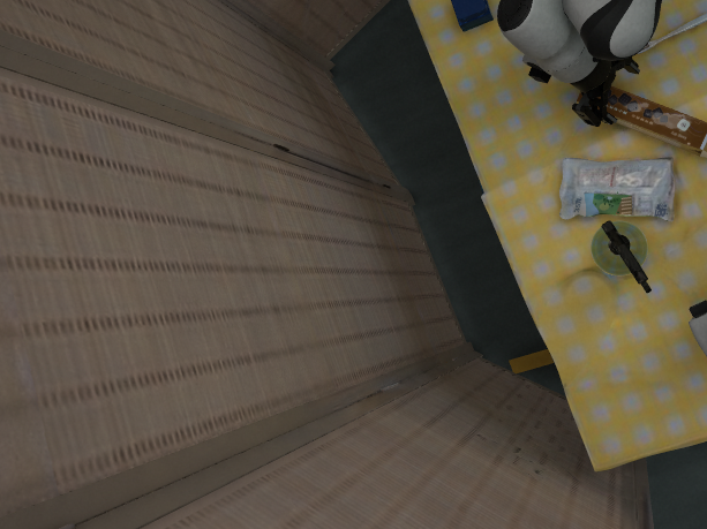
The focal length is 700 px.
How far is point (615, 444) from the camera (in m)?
1.242
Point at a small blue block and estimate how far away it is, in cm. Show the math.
Location: (468, 16)
Edge pixels: (454, 12), (487, 1)
Apparent size = sqrt((487 - 454)^2 + (12 - 1)^2) = 35 px
Real size: about 6.8 cm
Distance = focal length * real size / apparent size = 700 * 6.8 / 35 = 136.0 cm
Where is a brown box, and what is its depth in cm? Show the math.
Location: (666, 126)
Edge pixels: (656, 138), (668, 107)
Apparent size = sqrt((668 - 656)^2 + (138 - 107)^2) = 33 px
Real size: about 6.0 cm
Distance = focal length * real size / apparent size = 700 * 6.0 / 33 = 127.3 cm
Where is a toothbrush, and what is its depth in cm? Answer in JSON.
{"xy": [693, 22], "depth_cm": 126.8}
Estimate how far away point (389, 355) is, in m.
1.434
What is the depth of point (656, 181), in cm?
124.1
